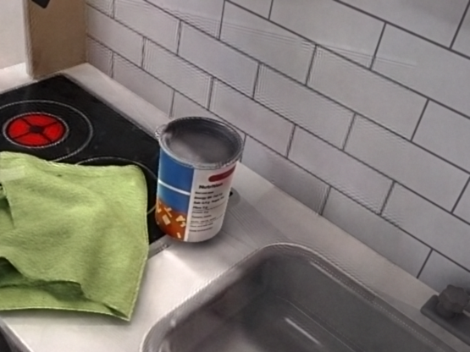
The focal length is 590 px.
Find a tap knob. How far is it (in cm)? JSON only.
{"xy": [450, 299], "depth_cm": 44.4}
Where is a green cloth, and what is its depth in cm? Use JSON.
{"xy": [70, 224], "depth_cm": 46.1}
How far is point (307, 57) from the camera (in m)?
0.48
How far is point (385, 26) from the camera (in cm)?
42.3
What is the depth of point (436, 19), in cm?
39.6
